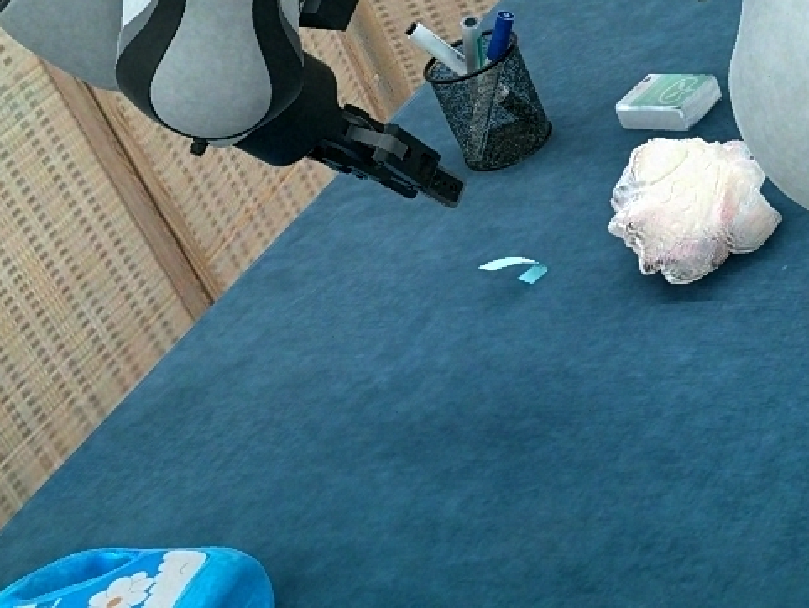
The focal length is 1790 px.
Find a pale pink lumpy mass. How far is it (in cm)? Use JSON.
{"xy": [658, 188], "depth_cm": 125.9}
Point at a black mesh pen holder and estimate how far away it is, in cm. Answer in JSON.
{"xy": [509, 138], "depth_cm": 160.6}
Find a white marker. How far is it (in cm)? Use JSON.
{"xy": [447, 59], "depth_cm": 156.8}
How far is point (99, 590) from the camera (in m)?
1.130
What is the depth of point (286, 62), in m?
0.947
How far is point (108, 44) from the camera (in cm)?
102.8
